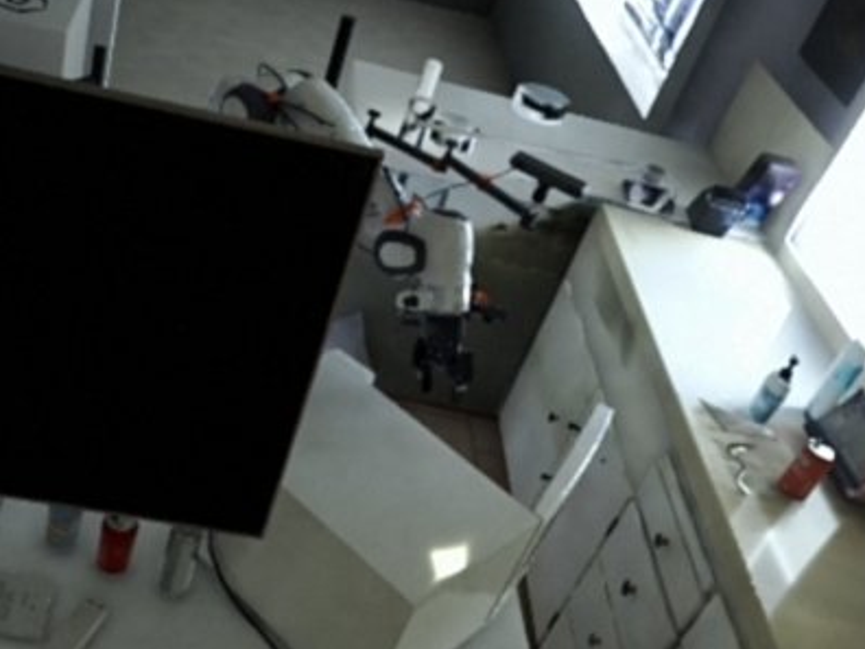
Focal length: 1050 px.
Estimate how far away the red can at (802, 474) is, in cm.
214.8
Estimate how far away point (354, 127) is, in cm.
191.4
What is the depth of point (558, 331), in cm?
328.3
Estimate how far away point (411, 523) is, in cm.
172.2
